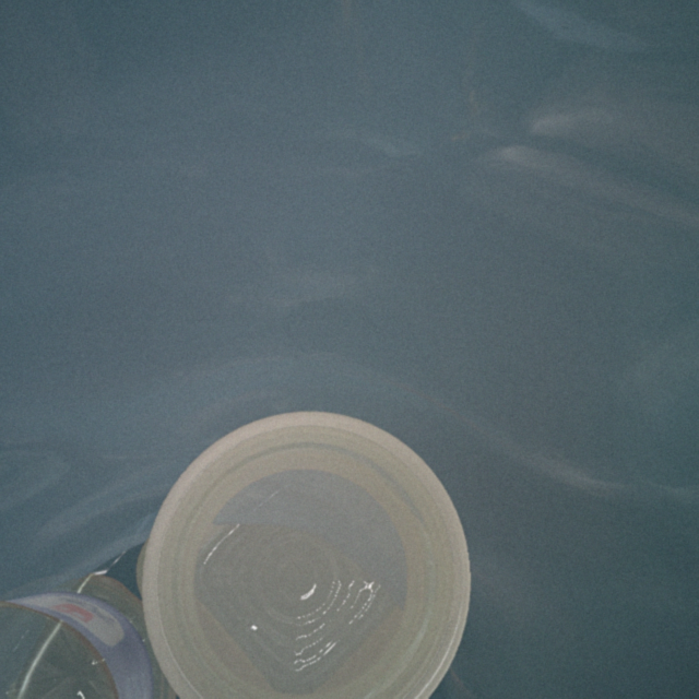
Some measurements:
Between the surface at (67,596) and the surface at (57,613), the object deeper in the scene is the surface at (67,596).
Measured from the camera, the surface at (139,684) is 16.1 cm away.
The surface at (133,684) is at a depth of 15.5 cm.
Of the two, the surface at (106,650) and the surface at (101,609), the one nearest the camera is the surface at (106,650).
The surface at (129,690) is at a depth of 14.9 cm.
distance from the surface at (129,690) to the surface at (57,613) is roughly 2.4 cm
